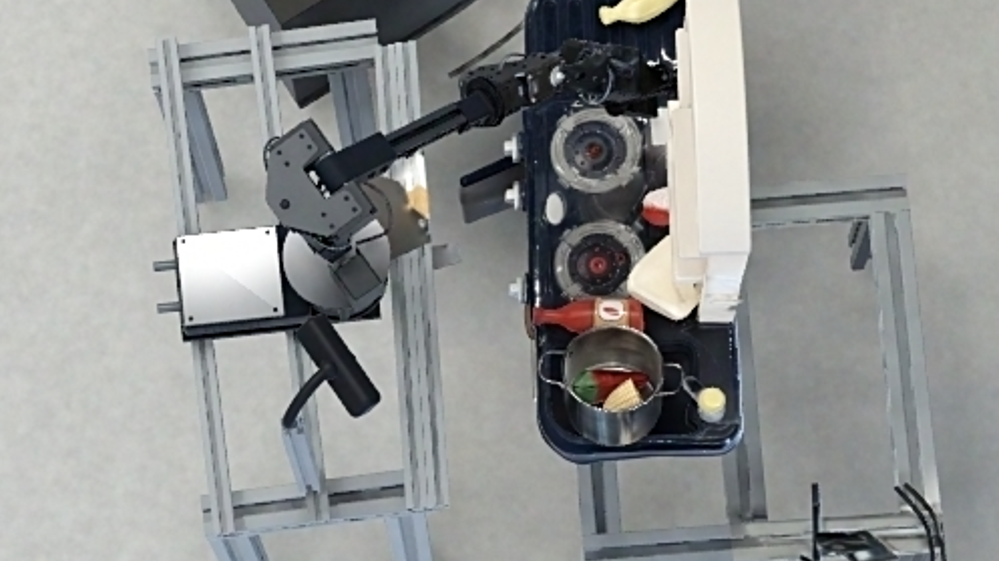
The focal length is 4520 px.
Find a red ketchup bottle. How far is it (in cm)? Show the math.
Location: (573, 320)
Edge pixels: (532, 317), (642, 313)
Size in pixels = √((642 − 532)² + (317 − 313)²) = 110 px
True size ≈ 10.2 cm
Distance from the camera = focal length × true size ÷ size in pixels = 4520 × 10.2 ÷ 110 = 419.1 cm
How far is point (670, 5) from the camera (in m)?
4.26
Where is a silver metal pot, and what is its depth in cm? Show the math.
Location: (630, 344)
Edge pixels: (571, 341), (654, 424)
Size in pixels = √((654 − 571)² + (424 − 341)²) = 117 px
True size ≈ 11.0 cm
Distance from the camera = focal length × true size ÷ size in pixels = 4520 × 11.0 ÷ 117 = 425.0 cm
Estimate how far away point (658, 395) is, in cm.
414.0
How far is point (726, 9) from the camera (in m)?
3.93
